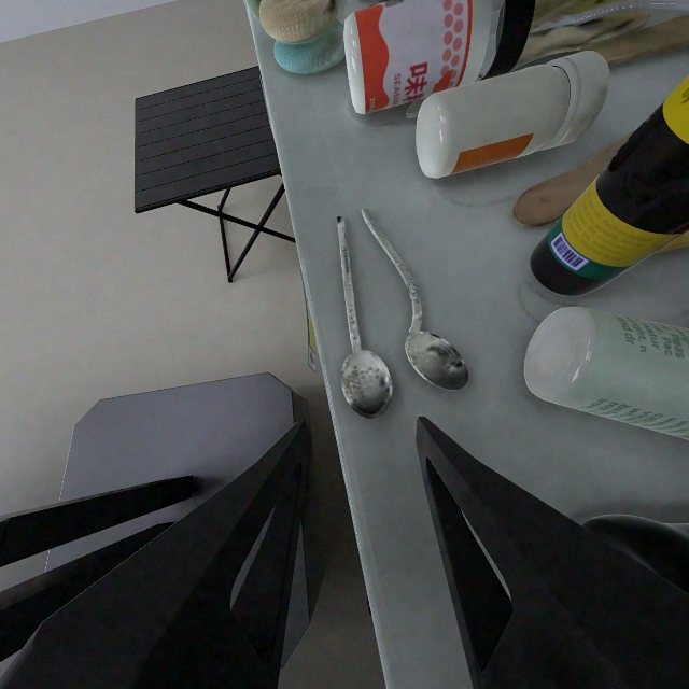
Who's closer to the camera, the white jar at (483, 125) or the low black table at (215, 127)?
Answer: The white jar.
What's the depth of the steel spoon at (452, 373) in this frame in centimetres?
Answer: 16.2 centimetres.
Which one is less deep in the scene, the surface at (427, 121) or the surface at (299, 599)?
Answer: The surface at (427, 121).
